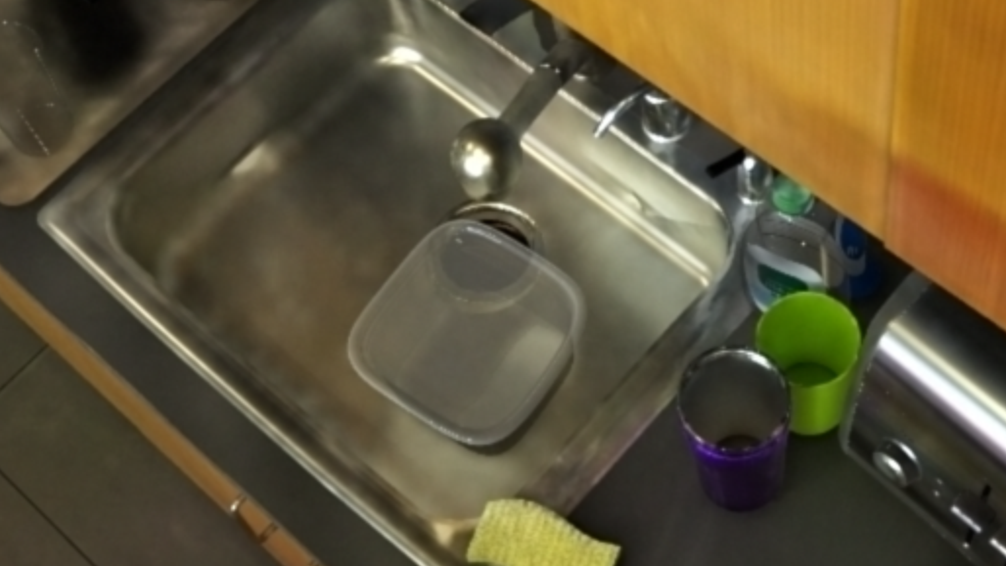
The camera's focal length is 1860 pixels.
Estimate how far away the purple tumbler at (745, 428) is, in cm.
134.6
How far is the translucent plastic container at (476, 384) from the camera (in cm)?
164.7
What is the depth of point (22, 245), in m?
1.68
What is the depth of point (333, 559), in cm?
148.6
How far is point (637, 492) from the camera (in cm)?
148.7
